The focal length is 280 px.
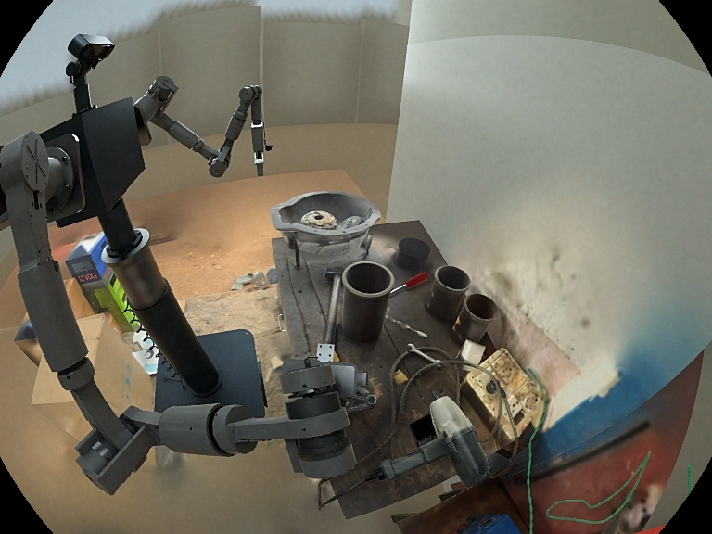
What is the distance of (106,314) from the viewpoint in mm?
1242

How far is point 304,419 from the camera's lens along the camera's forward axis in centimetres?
18.6

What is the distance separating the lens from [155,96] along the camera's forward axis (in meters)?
0.612

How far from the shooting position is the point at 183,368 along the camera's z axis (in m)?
0.855

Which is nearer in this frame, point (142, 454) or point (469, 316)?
point (142, 454)

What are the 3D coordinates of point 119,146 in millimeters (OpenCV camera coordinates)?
(-546, -277, 434)

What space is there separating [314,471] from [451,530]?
2.315 feet

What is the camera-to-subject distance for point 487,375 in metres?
0.577

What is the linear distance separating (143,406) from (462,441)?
1.452m

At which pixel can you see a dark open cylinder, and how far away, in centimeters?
(483, 309), 72.6 centimeters

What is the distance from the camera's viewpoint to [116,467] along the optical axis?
16.6 centimetres

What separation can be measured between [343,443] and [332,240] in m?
0.675

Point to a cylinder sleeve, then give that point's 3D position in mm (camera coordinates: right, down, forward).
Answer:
[371,301], at (34, 77, 611)

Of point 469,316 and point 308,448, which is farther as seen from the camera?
point 469,316

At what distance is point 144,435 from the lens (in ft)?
0.741

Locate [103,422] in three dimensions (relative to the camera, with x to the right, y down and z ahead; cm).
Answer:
(-29.5, 18.1, 19.1)

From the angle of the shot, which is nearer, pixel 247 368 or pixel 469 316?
pixel 469 316

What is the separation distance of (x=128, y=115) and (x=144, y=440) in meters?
0.710

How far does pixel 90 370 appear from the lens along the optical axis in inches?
7.74

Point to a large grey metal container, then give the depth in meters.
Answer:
(347, 243), 0.847 meters
